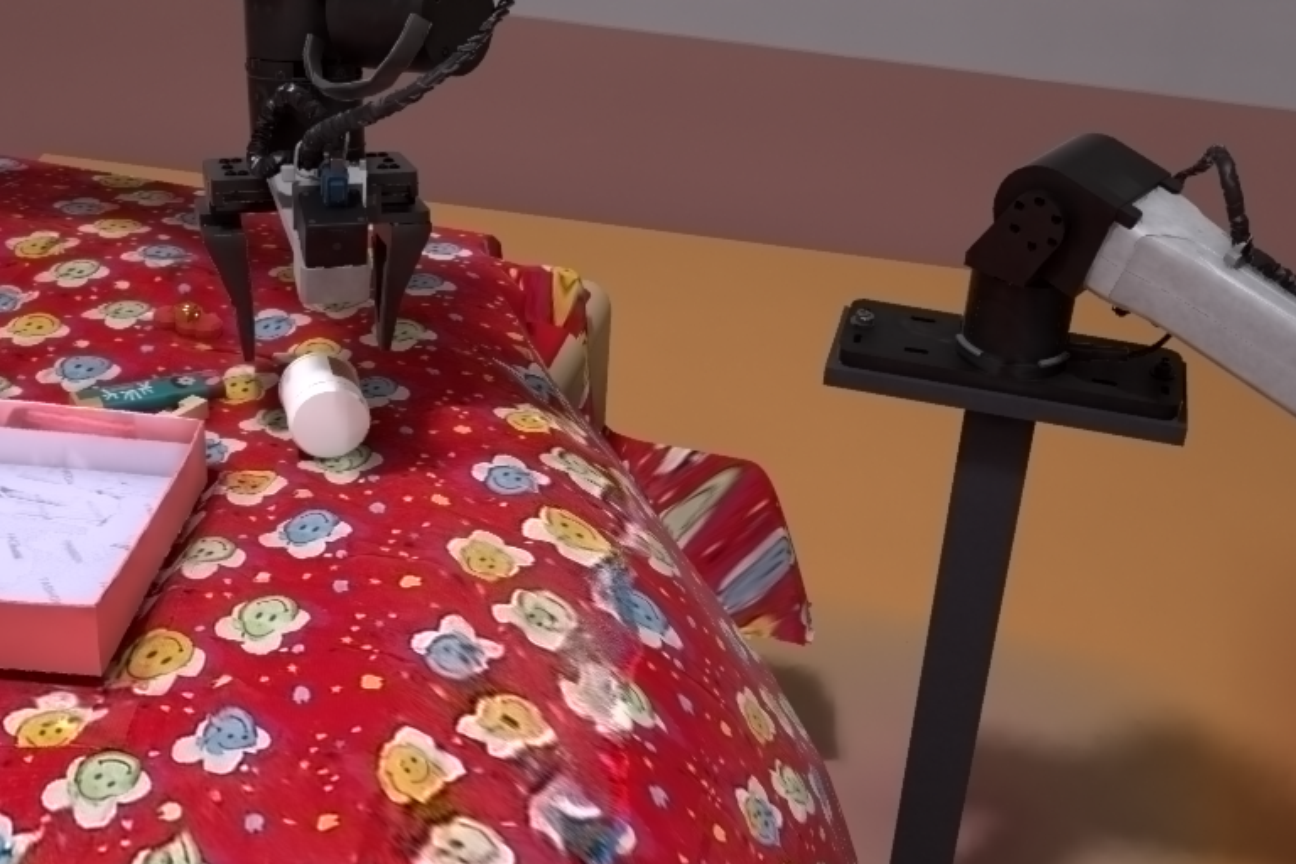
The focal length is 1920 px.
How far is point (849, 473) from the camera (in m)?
1.86
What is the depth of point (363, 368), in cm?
109.4
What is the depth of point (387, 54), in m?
0.91
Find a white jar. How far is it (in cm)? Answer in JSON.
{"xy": [331, 421], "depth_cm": 99.3}
